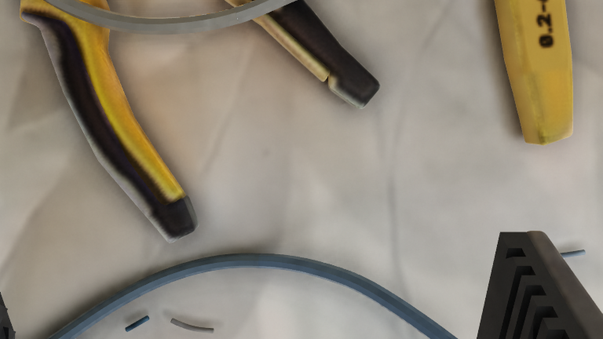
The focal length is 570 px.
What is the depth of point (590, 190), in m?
0.187
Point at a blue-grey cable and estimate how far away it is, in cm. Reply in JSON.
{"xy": [319, 267], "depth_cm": 17.3}
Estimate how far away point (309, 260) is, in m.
0.176
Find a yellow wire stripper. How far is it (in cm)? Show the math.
Position in the image: (531, 78)
Edges: (508, 74), (572, 66)
Span in the image = sqrt((572 - 508)^2 + (74 - 66)^2) = 64 px
Physical span ≈ 1.9 cm
Depth = focal length * physical span / span in the image = 570 * 1.9 / 64 = 16.9 cm
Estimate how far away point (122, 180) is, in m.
0.173
